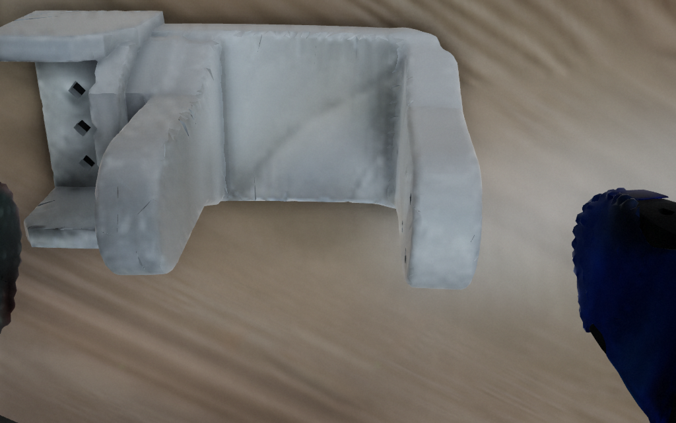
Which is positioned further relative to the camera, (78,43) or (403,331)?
(403,331)

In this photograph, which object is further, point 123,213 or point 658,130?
point 658,130

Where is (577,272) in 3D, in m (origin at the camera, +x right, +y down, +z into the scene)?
(0.037, 0.010, 0.112)

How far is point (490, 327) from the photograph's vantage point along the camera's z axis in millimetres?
181

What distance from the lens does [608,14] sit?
0.480ft

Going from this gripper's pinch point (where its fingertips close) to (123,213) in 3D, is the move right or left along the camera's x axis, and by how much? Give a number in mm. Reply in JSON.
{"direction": "left", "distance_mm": 24}

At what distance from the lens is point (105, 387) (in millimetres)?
194

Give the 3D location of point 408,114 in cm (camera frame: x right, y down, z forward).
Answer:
(1.2, -1.6, 12.1)

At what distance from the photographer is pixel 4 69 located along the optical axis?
6.12 inches

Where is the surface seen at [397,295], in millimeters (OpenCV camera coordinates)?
(15, 21, 178)

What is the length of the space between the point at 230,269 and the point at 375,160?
4.9 cm

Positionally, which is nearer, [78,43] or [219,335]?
[78,43]

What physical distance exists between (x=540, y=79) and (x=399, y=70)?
0.108 feet

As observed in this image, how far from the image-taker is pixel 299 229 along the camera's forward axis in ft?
0.559

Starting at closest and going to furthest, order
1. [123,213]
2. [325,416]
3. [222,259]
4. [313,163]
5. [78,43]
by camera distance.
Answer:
[123,213], [78,43], [313,163], [222,259], [325,416]

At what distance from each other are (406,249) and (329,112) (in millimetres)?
48

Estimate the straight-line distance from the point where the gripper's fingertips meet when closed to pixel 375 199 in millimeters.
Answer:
42

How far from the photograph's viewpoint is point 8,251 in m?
0.112

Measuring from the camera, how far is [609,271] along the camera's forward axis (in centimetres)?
10.3

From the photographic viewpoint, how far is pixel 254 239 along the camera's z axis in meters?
0.172

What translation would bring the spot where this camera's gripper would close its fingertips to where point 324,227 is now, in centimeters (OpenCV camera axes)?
(0.3, 0.5, 5.3)

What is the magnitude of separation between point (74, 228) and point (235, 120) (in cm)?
3.8

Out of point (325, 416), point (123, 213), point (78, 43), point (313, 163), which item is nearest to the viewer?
point (123, 213)

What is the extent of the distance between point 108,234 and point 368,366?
0.101 m

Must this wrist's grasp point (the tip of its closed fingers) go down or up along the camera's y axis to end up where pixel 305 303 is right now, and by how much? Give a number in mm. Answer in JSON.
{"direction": "down", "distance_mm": 24}

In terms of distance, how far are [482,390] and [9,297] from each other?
0.402ft

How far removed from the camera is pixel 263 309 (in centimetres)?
18.1
